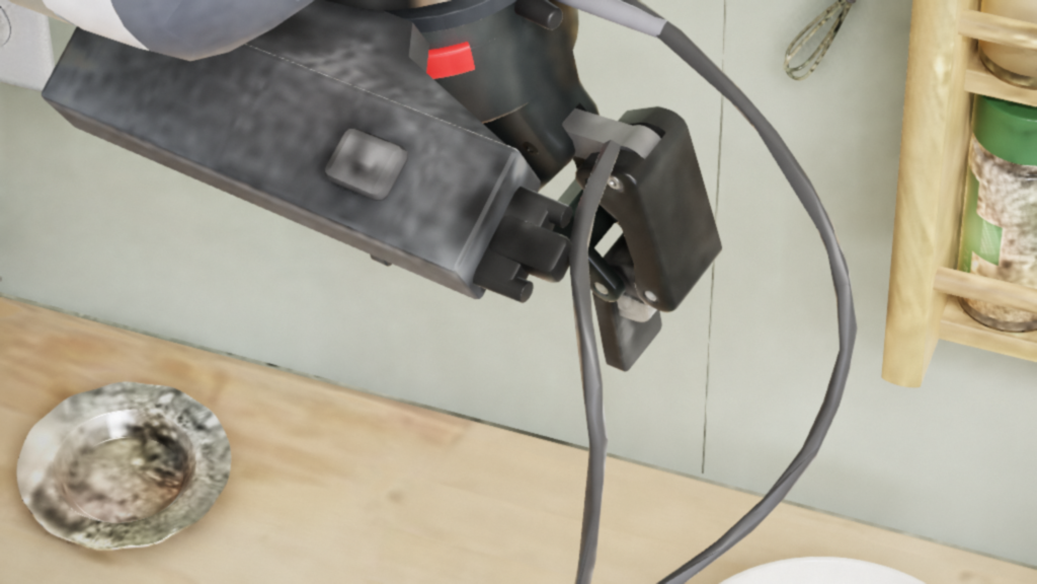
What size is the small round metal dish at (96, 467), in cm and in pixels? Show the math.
True size ≈ 10.0 cm
Edges: (16, 466), (230, 466)
Apparent size = 230 - 16 = 214 px
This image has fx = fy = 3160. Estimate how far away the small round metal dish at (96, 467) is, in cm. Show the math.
Distance = focal length × true size / apparent size = 3160 × 10.0 / 214 = 147.7 cm
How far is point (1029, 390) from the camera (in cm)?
137.9
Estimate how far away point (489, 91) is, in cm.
87.8
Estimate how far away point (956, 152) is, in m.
1.209
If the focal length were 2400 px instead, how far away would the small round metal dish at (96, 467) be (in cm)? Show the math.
Distance = focal length × true size / apparent size = 2400 × 10.0 / 214 = 112.1 cm
